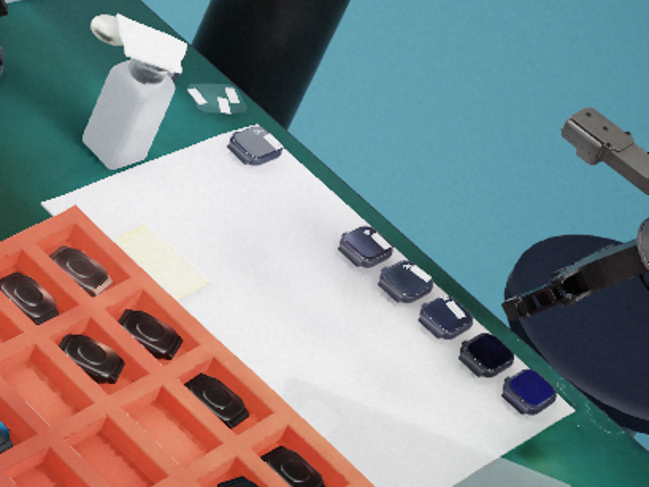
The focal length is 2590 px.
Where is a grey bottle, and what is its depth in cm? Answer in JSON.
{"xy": [132, 88], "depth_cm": 235.2}
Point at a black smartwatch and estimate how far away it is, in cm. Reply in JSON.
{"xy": [435, 318], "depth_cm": 236.9}
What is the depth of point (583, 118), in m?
2.211
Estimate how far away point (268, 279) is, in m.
2.355
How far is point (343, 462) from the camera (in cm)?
211.4
